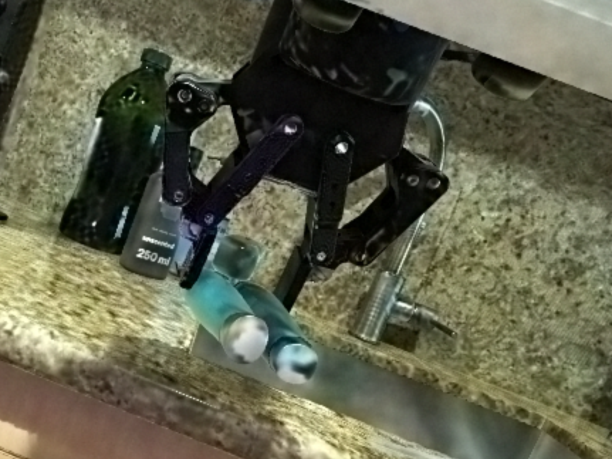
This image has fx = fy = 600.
Q: what is distance of the teal can opener located at (250, 324) to the camera
Answer in a sentence.
A: The camera sees the teal can opener located at (250, 324) at a depth of 22.6 cm.
Q: Depth estimate for the surface at (402, 327), please. Answer in a sentence.
A: The distance from the camera to the surface at (402, 327) is 104.0 cm.
Q: Can you tell how far the surface at (523, 63) is from the camera? Answer in a sentence.
A: The surface at (523, 63) appears at a camera distance of 19.6 cm.
Q: Taking the surface at (75, 321) as the closer one, how much farther is the surface at (386, 286)? Answer in a sentence.
A: The depth offset of the surface at (386, 286) relative to the surface at (75, 321) is 52.8 cm.
Q: How far back from the lens is the surface at (139, 220)? Answer in a sentence.
A: Seen from the camera, the surface at (139, 220) lies at a depth of 72.2 cm.
Q: Please tell me the depth of the surface at (284, 263) as seen from the camera. Answer in a sentence.
A: Relative to the camera, the surface at (284, 263) sits at a depth of 101.0 cm.
Q: Give the 3D distance separating the teal can opener located at (250, 324) and the surface at (46, 132). Answer in a sentence.
A: A string stretched from the teal can opener located at (250, 324) to the surface at (46, 132) would measure 85.8 cm.
Q: Tell me if the surface at (46, 132) is beyond 40 cm from the camera. Reply YES or NO.
A: YES
